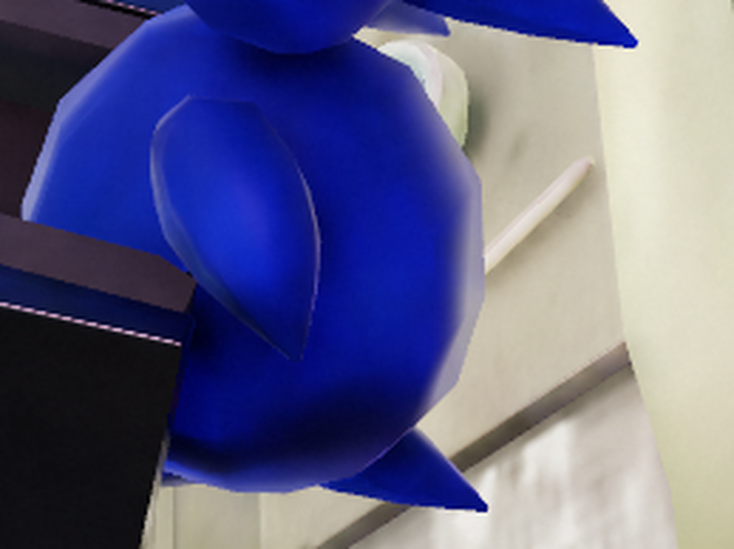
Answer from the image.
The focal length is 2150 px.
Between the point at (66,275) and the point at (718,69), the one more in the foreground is the point at (66,275).
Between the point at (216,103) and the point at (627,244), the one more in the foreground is the point at (216,103).
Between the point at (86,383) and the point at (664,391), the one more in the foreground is the point at (86,383).
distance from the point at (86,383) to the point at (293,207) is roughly 18 mm
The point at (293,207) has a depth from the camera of 148 mm.
